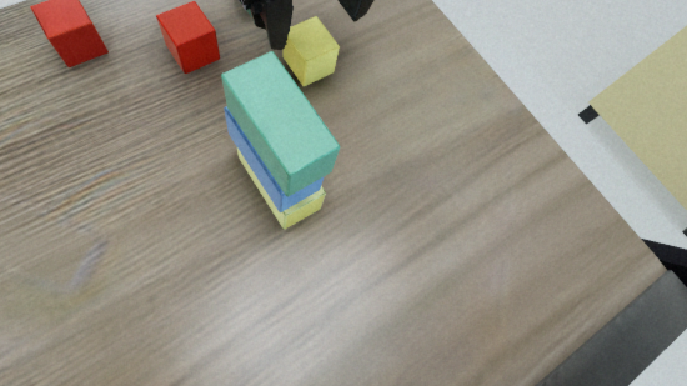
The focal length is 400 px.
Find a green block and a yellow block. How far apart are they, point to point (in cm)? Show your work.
Green block: pixel (252, 103), depth ~ 18.5 cm
Yellow block: pixel (305, 51), depth ~ 27.0 cm
Offset in the image plane ~ 6.2 cm
Depth offset = 27.0 - 18.5 = 8.5 cm
Distance = sqrt(offset in the image plane**2 + depth offset**2) = sqrt(6.2**2 + 8.5**2) = 10.5 cm
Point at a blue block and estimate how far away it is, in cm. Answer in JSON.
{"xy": [247, 155], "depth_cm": 22.5}
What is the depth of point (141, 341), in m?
0.227
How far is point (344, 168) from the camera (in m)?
0.277
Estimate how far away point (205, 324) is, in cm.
23.4
